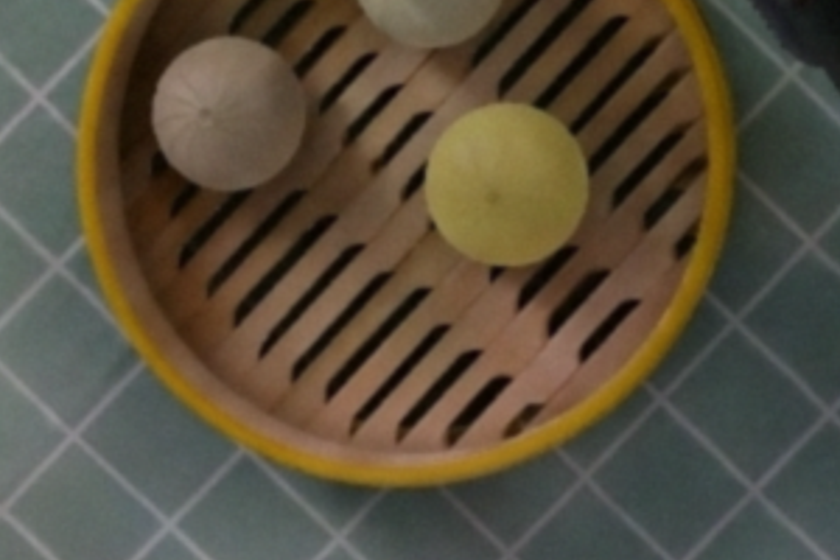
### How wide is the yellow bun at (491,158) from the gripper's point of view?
about 2.1 inches

